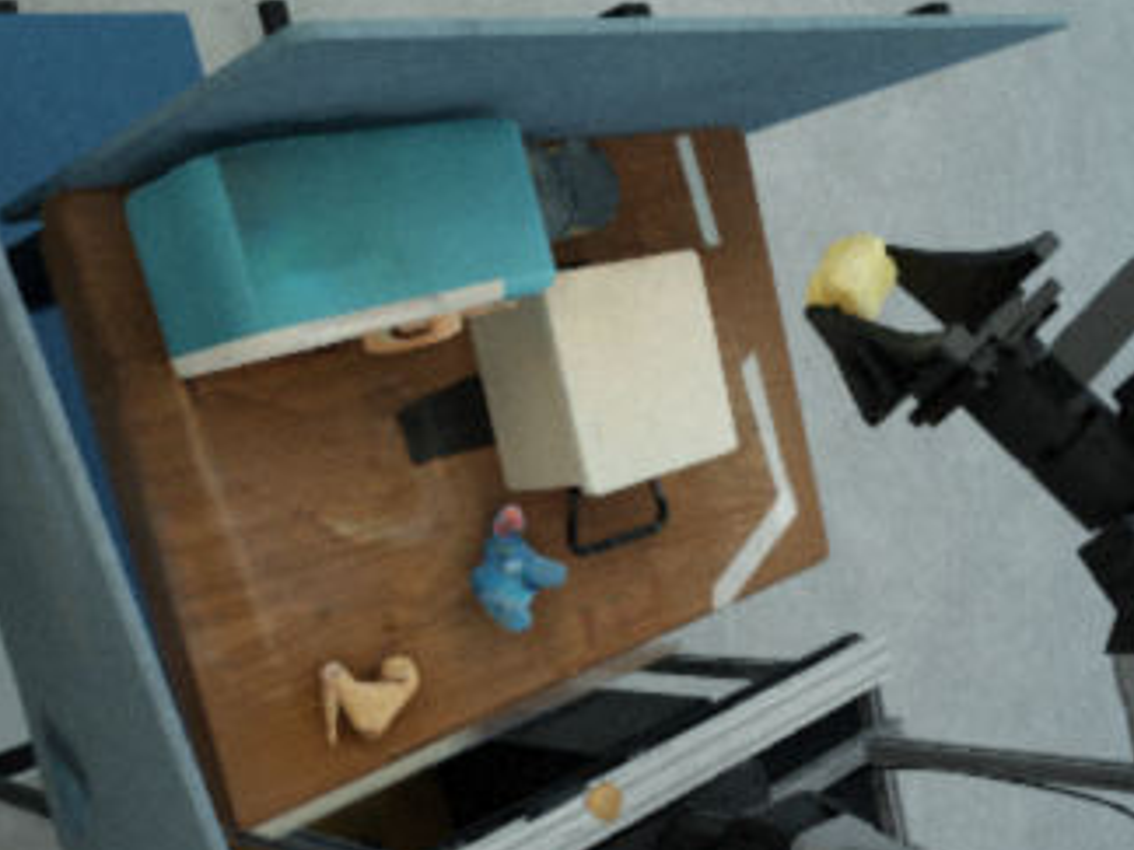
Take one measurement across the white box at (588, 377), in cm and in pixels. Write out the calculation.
Physical span ≈ 23.6 cm
Opposite edges: (395, 418), (716, 350)
Span in the image = √((716 - 395)² + (418 - 350)²) = 328 px
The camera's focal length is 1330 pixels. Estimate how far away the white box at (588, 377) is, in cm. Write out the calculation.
Depth = focal length · physical span / span in the image = 1330 · 23.6 / 328 = 95.7 cm
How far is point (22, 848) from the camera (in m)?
1.339
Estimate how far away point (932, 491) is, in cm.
243.3
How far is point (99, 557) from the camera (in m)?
0.627
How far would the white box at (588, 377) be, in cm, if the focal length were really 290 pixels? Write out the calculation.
Depth = focal length · physical span / span in the image = 290 · 23.6 / 328 = 20.9 cm
